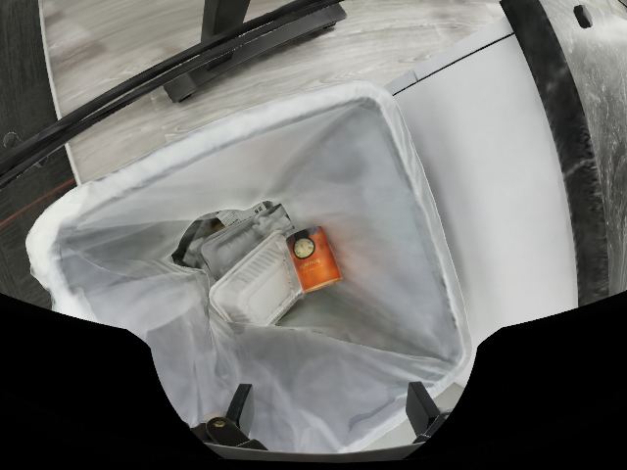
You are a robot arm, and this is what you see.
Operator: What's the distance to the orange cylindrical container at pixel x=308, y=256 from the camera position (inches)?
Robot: about 22 inches
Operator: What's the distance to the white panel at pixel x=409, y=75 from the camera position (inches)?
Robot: about 15 inches
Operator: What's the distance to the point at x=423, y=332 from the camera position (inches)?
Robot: about 17 inches
